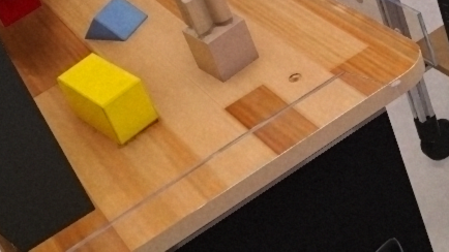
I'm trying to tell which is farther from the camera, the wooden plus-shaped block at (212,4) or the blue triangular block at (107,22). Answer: The blue triangular block is more distant.
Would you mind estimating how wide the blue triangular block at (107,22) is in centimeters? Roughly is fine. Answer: About 3 cm across.
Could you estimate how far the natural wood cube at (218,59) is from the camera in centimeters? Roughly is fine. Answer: It's 59 cm away.
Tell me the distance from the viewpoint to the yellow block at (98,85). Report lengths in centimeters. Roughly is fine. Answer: Close to 58 cm.
